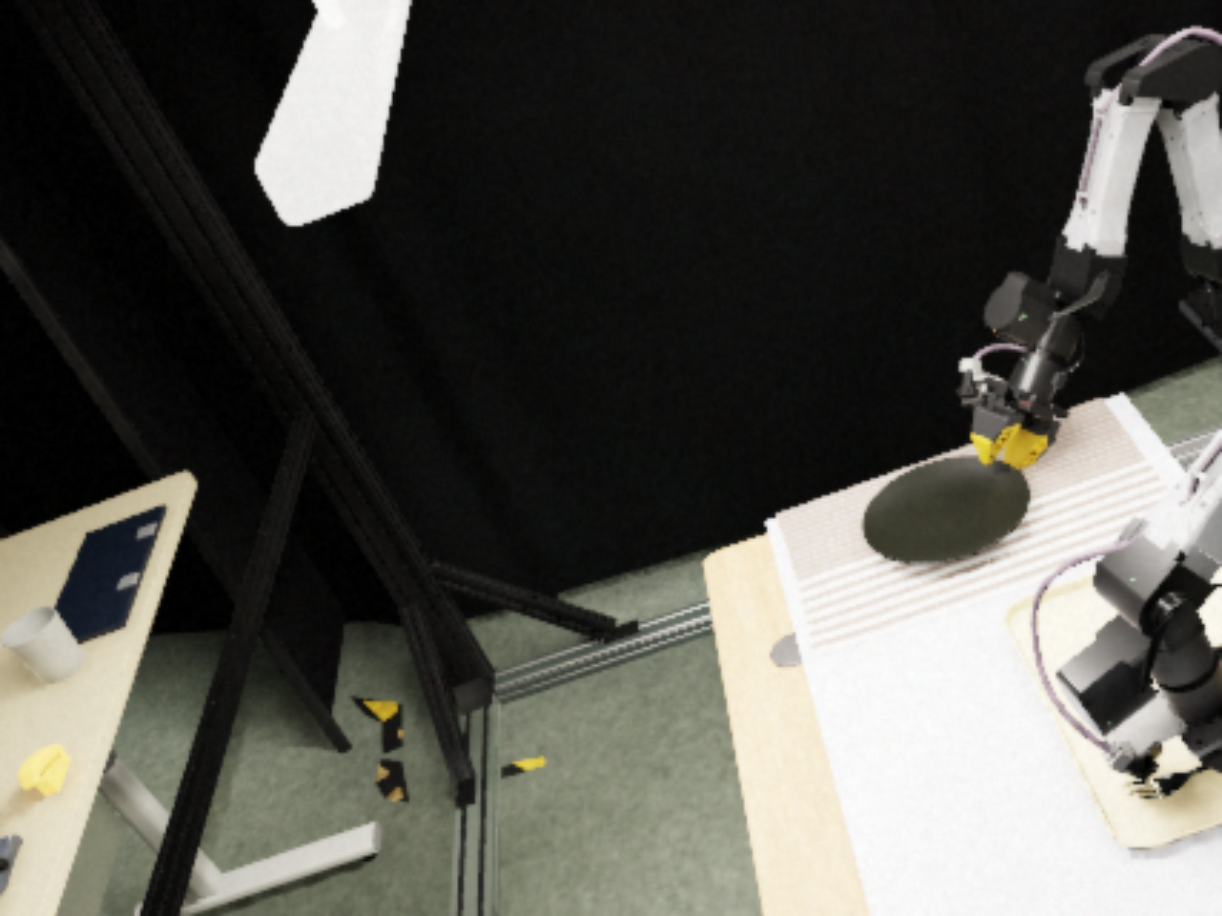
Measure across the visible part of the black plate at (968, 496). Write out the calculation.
True size ≈ 20.9 cm
Opposite edges: (864, 538), (1027, 483)
Size in the image = √((1027 − 864)² + (538 − 483)²) = 172 px
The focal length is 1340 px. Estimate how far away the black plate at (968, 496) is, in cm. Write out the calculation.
Depth = focal length × true size / size in the image = 1340 × 20.9 / 172 = 162.8 cm
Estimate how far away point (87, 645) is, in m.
2.007
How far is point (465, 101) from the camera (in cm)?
236.7
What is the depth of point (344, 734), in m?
2.965
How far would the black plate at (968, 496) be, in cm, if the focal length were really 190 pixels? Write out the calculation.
Depth = focal length × true size / size in the image = 190 × 20.9 / 172 = 23.1 cm
